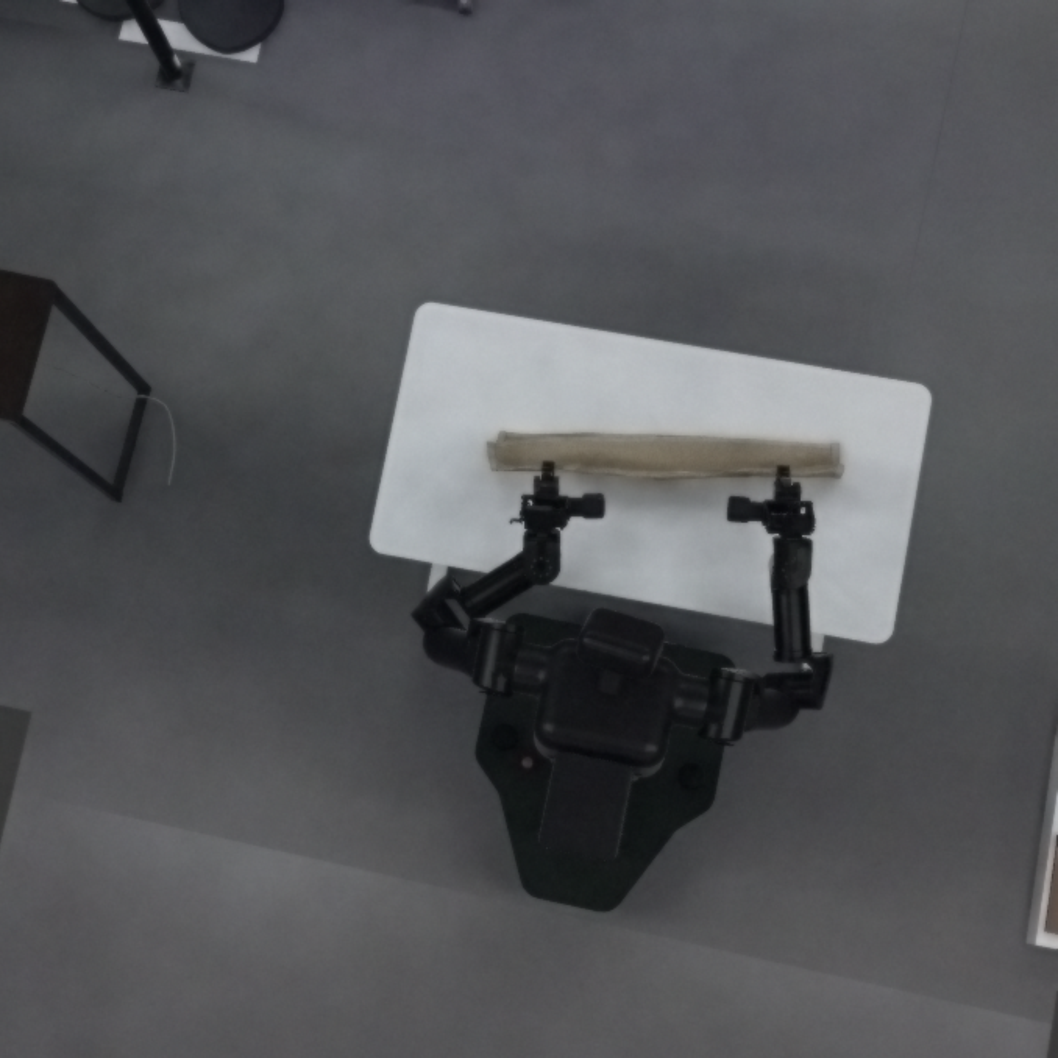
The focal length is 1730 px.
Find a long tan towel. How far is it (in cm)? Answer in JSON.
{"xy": [657, 450], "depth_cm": 392.8}
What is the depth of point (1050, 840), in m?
4.412
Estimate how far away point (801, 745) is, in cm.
459.1
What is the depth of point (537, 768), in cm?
431.9
